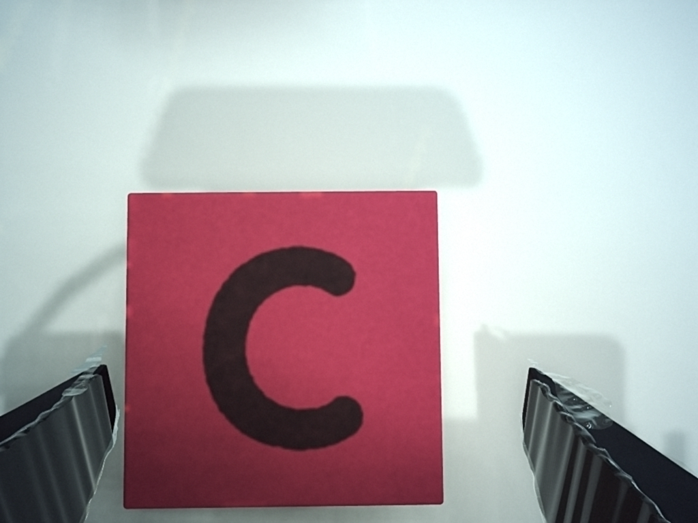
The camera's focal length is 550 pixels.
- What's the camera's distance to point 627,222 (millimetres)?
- Somewhere near 140 millimetres.
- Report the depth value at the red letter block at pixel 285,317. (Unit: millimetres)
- Its depth is about 87 millimetres.
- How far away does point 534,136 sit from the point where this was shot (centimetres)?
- Point 534,136 sits about 14.1 centimetres away.
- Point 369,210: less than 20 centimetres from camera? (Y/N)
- Y
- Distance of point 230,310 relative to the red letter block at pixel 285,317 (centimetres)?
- It's about 0.9 centimetres.
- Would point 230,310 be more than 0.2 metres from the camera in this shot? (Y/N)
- N
